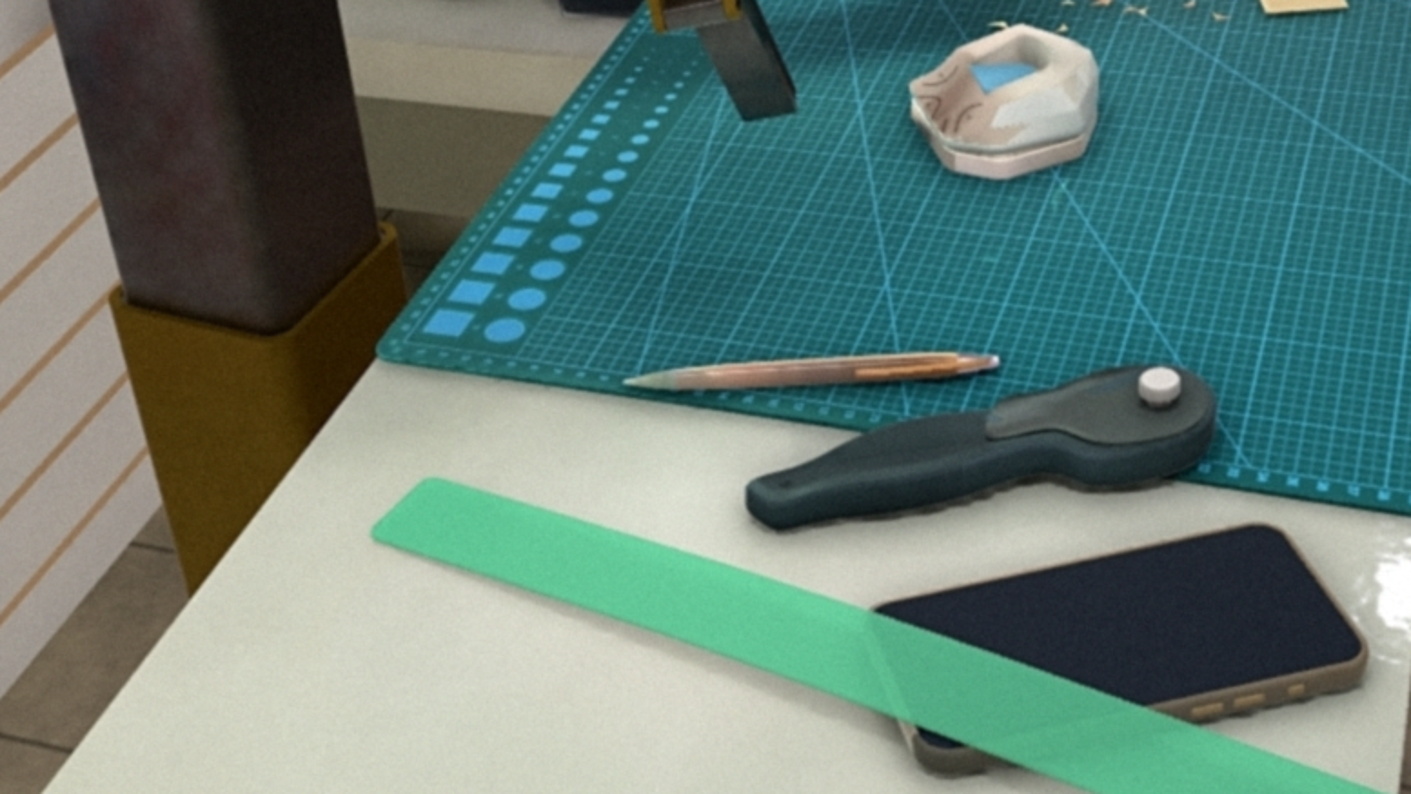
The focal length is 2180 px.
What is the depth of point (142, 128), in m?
1.443
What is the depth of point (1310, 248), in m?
0.887
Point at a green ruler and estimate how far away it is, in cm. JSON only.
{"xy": [943, 682], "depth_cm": 68.7}
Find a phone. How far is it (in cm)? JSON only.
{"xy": [1250, 633], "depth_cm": 69.5}
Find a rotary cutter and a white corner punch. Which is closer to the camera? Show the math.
Rotary cutter: at (1101, 424), depth ≈ 77.3 cm
White corner punch: at (1016, 102), depth ≈ 95.2 cm
Comparison: 77.3 < 95.2
Closer: rotary cutter
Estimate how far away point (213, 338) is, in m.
1.509
